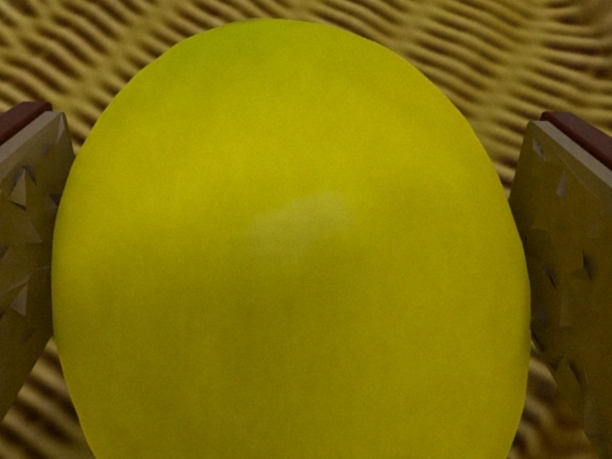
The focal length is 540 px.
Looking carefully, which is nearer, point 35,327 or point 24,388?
point 35,327

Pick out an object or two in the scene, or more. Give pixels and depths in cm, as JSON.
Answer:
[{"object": "yellow lemon", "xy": [386, 308], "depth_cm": 4.4}]

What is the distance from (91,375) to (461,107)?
0.433 feet

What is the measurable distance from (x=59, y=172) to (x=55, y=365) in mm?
76

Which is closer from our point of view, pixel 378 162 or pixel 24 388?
pixel 378 162

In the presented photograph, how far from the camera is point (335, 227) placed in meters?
0.044

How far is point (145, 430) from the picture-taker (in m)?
0.048

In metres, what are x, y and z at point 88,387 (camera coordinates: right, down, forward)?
(-0.021, 0.015, 0.052)

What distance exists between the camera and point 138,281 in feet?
0.150

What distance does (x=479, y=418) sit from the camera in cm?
5.2

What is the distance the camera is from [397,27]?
6.51 inches

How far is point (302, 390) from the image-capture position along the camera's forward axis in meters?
0.044

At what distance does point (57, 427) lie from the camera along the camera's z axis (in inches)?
4.64

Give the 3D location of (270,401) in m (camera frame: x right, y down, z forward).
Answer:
(-0.003, 0.014, 0.044)

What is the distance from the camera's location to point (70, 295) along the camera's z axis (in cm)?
5.1

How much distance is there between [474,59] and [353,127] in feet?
0.431

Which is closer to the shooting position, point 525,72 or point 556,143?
point 556,143

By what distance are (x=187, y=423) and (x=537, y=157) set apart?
0.047 meters
